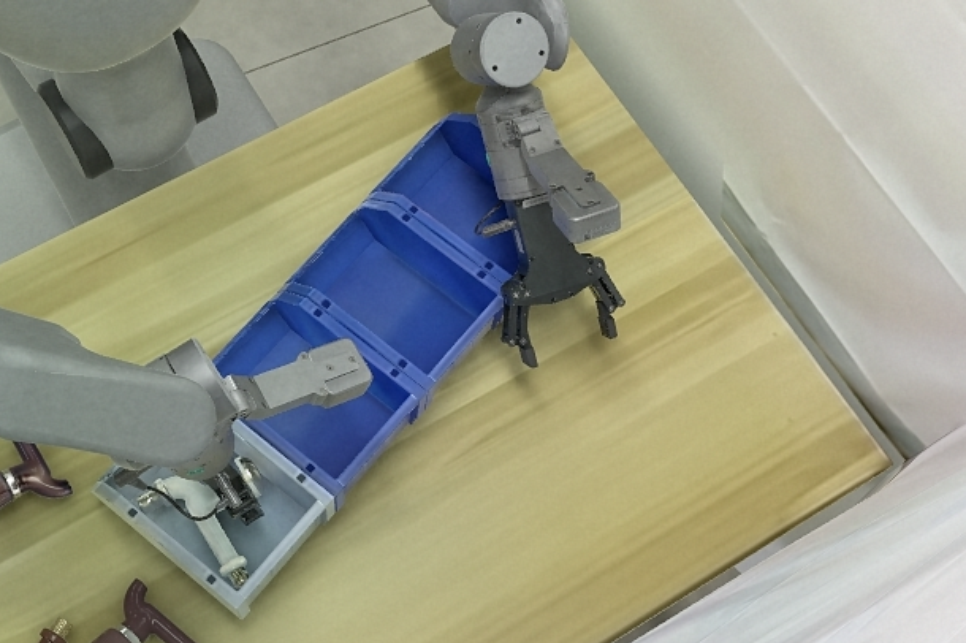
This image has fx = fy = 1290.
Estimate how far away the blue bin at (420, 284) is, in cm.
120.4
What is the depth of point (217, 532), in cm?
113.2
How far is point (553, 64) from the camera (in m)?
1.062
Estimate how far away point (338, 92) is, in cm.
217.4
